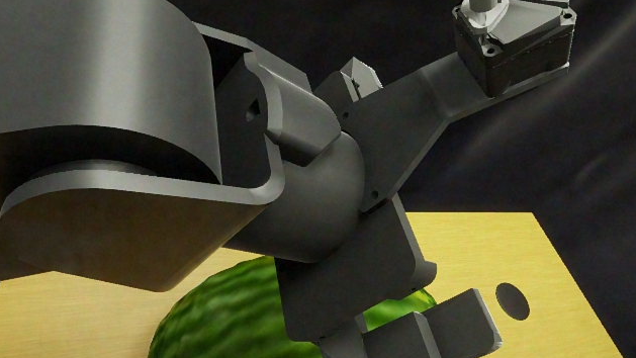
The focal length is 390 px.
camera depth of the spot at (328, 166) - 13 cm
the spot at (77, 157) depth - 8 cm
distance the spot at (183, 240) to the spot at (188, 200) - 2 cm
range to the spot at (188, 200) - 9 cm
